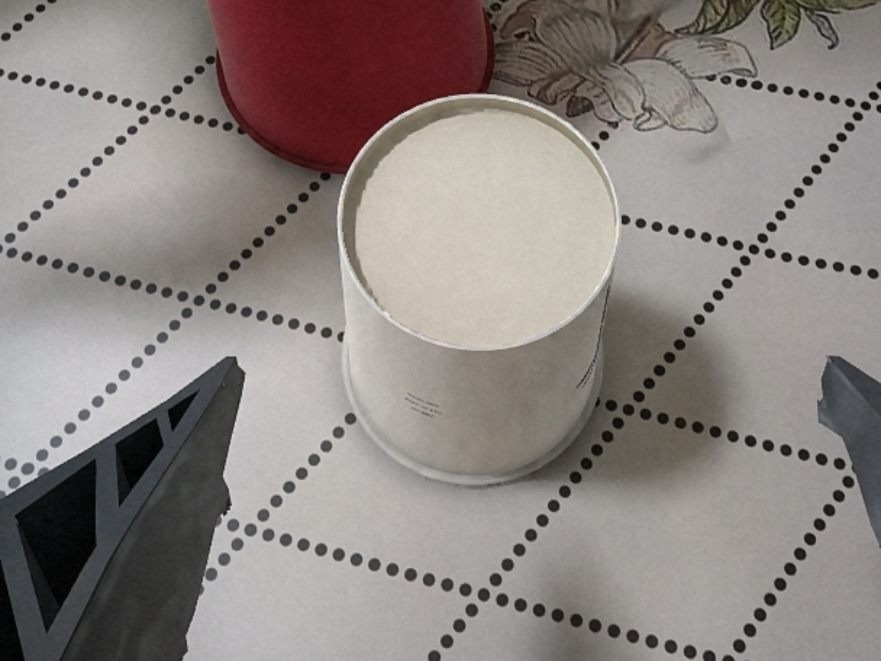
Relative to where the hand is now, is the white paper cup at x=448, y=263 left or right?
Left
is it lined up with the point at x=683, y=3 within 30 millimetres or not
No
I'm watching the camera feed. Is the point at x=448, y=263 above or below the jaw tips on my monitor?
Above
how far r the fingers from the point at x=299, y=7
Approximately 125 millimetres
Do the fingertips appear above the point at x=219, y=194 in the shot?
No
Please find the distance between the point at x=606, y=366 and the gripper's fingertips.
Approximately 119 millimetres
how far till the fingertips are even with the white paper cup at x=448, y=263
Approximately 40 millimetres
